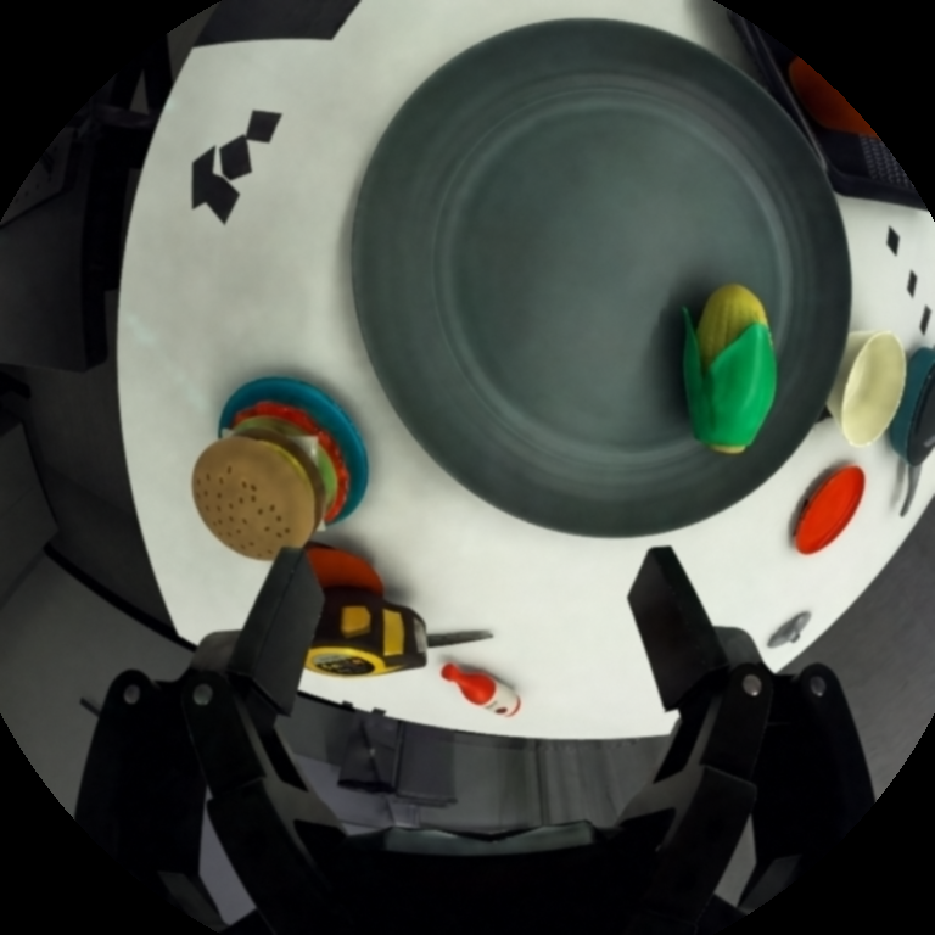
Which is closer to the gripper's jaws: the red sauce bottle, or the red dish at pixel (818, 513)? red sauce bottle
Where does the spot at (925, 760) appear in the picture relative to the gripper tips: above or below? Below
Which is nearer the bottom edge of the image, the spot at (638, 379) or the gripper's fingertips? The gripper's fingertips
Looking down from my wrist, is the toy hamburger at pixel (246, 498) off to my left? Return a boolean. True
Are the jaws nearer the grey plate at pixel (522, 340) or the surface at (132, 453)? grey plate at pixel (522, 340)
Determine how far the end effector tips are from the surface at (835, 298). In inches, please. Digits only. 9
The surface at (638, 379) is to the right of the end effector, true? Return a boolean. True
